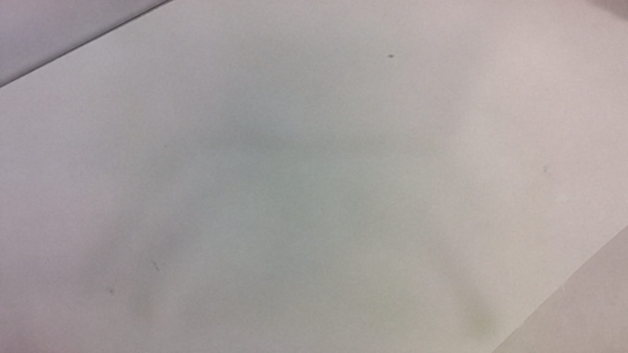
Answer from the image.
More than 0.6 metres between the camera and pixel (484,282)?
no
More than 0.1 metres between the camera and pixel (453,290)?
yes
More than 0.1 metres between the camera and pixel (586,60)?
yes
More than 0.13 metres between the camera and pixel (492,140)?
yes
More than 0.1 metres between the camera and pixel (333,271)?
yes
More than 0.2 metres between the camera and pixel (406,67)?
yes
